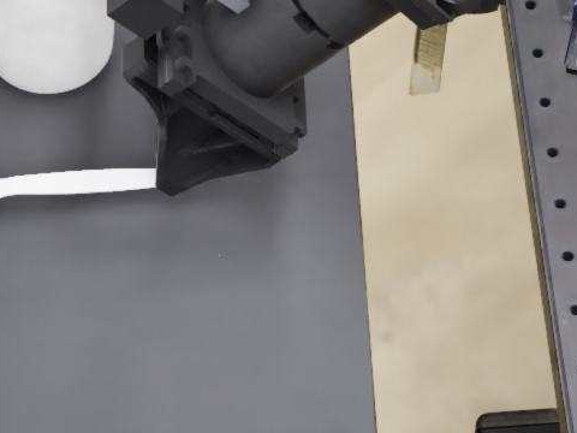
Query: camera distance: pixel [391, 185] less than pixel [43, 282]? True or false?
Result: False.
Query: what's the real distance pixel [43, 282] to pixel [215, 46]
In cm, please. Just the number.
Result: 18
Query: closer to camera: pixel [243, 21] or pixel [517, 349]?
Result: pixel [243, 21]
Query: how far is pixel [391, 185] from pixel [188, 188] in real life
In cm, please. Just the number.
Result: 94
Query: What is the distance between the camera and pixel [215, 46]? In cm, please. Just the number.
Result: 141
